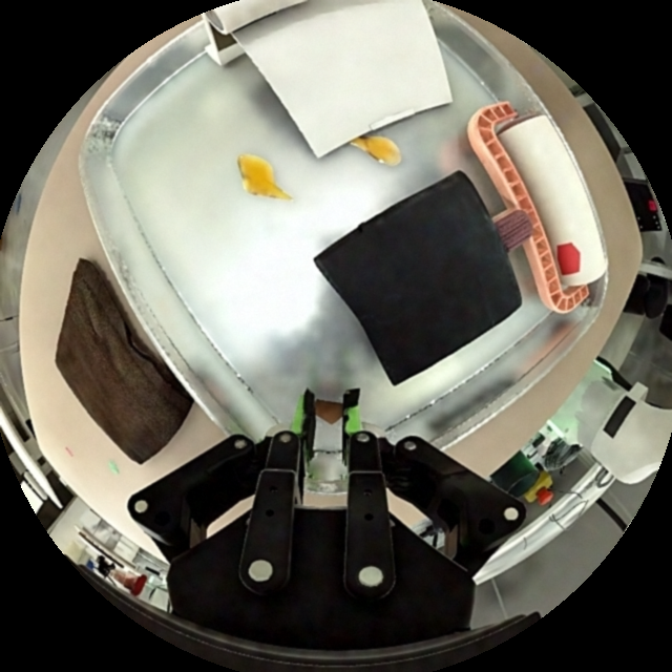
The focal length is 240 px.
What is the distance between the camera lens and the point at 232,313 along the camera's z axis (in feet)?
0.435

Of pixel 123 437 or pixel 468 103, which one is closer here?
pixel 468 103

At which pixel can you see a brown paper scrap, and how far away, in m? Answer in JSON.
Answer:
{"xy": [334, 410], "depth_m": 0.137}

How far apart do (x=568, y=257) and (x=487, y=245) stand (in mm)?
63

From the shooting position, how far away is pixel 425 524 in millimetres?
433

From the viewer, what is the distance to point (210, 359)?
133 millimetres

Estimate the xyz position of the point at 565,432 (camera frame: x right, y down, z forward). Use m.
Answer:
(0.357, 0.149, 0.231)

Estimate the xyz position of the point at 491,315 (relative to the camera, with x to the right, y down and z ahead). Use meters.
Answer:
(0.082, -0.011, 0.109)

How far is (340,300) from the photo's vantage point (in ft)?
0.431

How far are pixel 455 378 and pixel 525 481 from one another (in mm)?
402

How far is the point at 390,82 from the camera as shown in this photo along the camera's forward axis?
74mm

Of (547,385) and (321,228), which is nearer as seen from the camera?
(321,228)

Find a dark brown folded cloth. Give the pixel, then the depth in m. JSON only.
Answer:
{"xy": [98, 362], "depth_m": 0.135}

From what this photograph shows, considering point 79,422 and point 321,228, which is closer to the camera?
point 321,228

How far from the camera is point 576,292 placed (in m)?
0.100

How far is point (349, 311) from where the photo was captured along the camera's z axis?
133 millimetres

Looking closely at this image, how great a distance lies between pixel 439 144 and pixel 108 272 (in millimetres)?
248

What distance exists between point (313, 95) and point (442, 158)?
81 mm

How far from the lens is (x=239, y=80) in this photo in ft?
0.277
